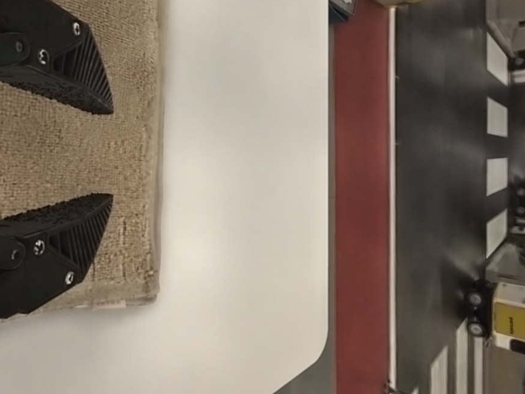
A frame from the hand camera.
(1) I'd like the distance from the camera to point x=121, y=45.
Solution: Around 29.4 cm.
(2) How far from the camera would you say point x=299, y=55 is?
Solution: 48.6 cm from the camera.
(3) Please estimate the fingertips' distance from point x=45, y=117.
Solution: My estimate: 8.6 cm.
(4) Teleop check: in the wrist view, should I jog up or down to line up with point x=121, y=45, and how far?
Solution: Nudge it 8.7 cm up.
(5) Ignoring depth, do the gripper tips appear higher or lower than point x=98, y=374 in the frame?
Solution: The gripper tips are higher in the frame.
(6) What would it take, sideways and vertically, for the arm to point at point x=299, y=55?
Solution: Translate 11.8 cm to the right and 13.3 cm up.
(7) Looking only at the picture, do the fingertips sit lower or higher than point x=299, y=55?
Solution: In the picture, the fingertips appear lower than point x=299, y=55.
